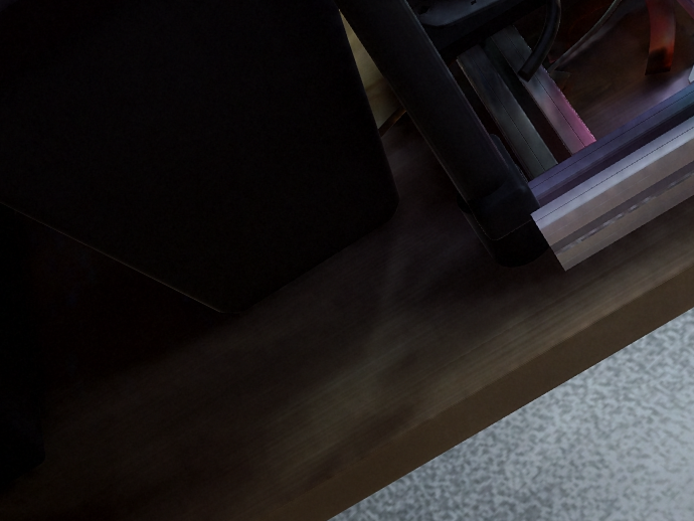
Need depth of the spot at (574, 0) from the camera. Tell me briefly.

Estimated at 943 mm.

Could you estimate how far the spot at (119, 274) is from the camera? Tell me briefly.

Roughly 992 mm.

How far does the camera sit from the spot at (411, 126)? Tell me briefly.

It's roughly 940 mm from the lens.

Please report the distance between the lens and the spot at (185, 336). Tell me briefly.

Estimated at 914 mm.

depth of the spot at (140, 376)
Tell me briefly.

910 mm or so.

How far does the spot at (480, 236) lie from the point of view of this shot? Tell me briefly.

I'd say 807 mm.

What's the z-distance of the spot at (463, 126) from the camera? Tell me briefly.

The depth is 754 mm.

Distance, the spot at (119, 274) to the spot at (574, 0)? Tell me briefly.

It's about 341 mm.

